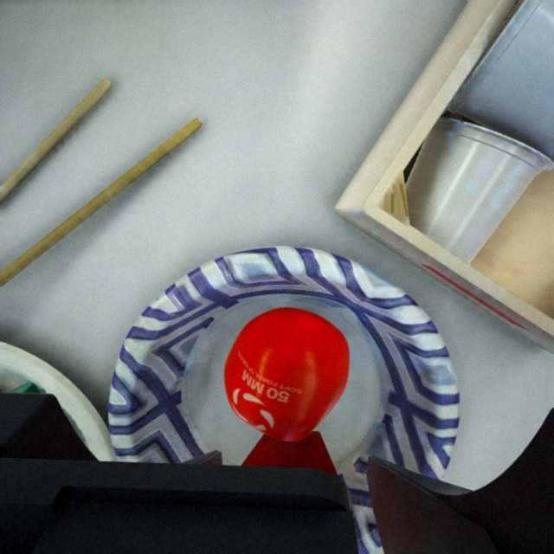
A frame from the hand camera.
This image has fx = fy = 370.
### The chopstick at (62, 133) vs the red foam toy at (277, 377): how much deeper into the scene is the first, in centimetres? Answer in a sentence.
The camera's distance to the chopstick at (62, 133) is greater than its distance to the red foam toy at (277, 377) by 2.2 cm.

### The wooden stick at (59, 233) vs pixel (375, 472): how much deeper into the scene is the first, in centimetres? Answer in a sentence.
The camera's distance to the wooden stick at (59, 233) is greater than its distance to pixel (375, 472) by 3.2 cm.

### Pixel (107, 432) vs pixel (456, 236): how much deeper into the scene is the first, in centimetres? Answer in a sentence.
The camera's distance to pixel (107, 432) is greater than its distance to pixel (456, 236) by 4.1 cm.

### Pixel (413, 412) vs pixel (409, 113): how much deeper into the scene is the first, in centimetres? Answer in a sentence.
The camera's distance to pixel (413, 412) is greater than its distance to pixel (409, 113) by 3.5 cm.

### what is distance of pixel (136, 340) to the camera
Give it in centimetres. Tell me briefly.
The range from the camera to pixel (136, 340) is 15.0 cm.

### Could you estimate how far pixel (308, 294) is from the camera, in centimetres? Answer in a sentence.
Judging by eye, pixel (308, 294) is 17.5 cm from the camera.

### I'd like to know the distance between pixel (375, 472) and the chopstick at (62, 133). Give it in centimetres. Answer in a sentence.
Between pixel (375, 472) and the chopstick at (62, 133), the distance is 19.3 cm.

